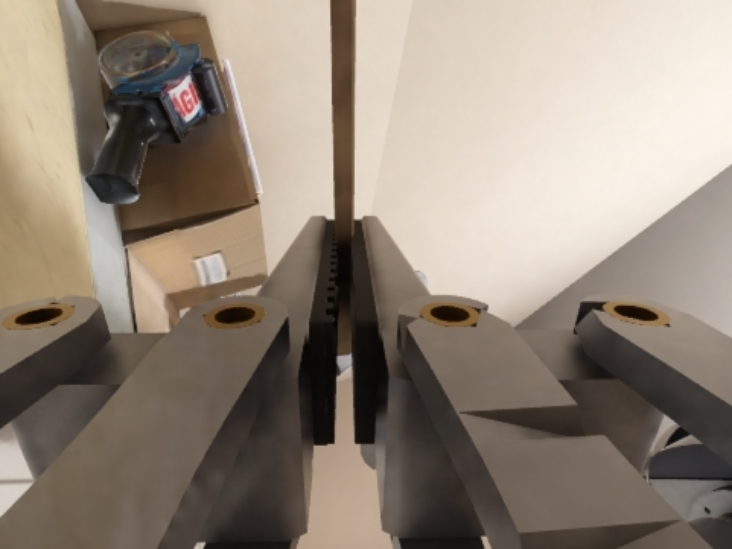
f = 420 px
If I'm looking through this camera, how far away is the tape gun at (140, 116) in m? Tell me briefly.
I'd say 0.473 m.
If I'm looking through this camera, how far away is point (554, 41) in m? Tell me briefly.
Roughly 0.968 m from the viewpoint.
What depth does the camera see point (524, 11) at in m? Tell me briefly.
0.871 m, roughly.
I want the depth gap: how far behind point (186, 108) is point (624, 82) in m? Tell me briefly.
0.672 m more distance.
Is it more than 3 m from the camera to point (545, 149)? Return a boolean.
false
In the actual world, the tape gun at (140, 116) is how far from point (186, 108) in m? Tell me briefly.
Best guess: 0.055 m.
What's the z-distance of point (557, 396) from the camera in m? Tell me briefly.
Somewhere near 0.030 m.
